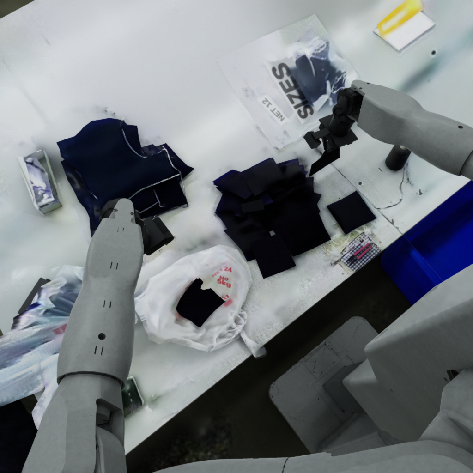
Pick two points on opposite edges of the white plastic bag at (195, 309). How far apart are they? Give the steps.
Physical size ≈ 30.0 cm
Edges: (141, 321), (244, 300)
Size in the image = √((244 - 141)² + (321 - 300)²) = 105 px
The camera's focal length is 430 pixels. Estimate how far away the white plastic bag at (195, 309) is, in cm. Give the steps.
Distance = focal length × physical size / size in the image = 430 × 30.0 / 105 = 122.9 cm
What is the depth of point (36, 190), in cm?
140.3
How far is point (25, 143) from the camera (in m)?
1.515
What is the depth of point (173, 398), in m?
1.198
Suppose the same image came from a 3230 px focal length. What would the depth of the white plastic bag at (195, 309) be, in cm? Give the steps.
Distance = focal length × physical size / size in the image = 3230 × 30.0 / 105 = 922.9 cm
